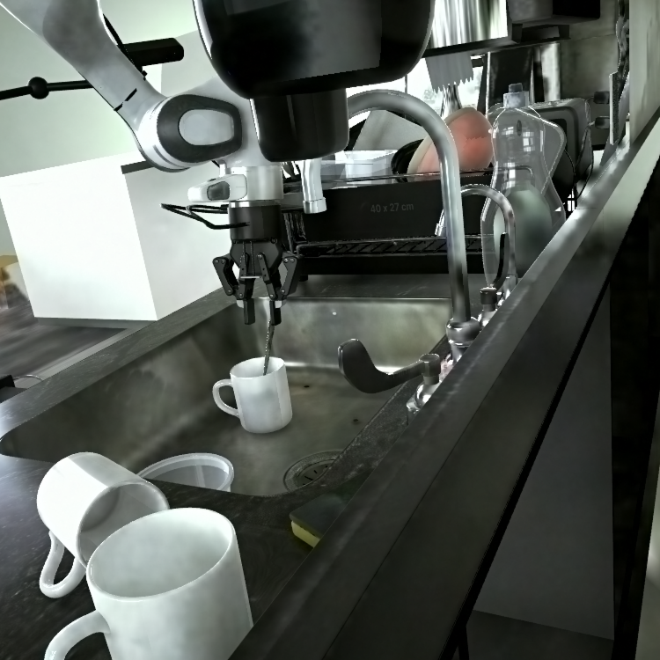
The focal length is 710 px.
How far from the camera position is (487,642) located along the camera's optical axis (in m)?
1.392

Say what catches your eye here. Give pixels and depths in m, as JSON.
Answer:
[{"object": "white cup", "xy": [264, 399], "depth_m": 0.987}, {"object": "faucet lever", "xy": [365, 374], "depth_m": 0.599}]

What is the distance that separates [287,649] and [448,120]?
35.08 inches

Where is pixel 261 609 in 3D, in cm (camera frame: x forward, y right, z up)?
(45.7, -4.4, -17.9)

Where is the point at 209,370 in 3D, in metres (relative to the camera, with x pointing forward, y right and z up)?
(1.098, -0.184, -0.063)

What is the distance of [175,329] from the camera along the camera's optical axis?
1060 millimetres

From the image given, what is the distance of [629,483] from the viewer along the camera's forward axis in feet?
5.996

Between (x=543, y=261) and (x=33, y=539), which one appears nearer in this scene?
(x=33, y=539)

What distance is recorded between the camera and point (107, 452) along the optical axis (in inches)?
35.97

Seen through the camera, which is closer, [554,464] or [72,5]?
[72,5]

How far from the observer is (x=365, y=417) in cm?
101.1

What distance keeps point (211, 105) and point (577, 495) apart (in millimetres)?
913

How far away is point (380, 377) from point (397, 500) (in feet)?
0.809

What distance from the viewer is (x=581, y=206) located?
987mm

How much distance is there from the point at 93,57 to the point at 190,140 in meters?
0.183

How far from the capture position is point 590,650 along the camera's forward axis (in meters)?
1.339

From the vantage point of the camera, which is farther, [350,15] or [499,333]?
[499,333]

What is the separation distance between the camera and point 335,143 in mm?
410
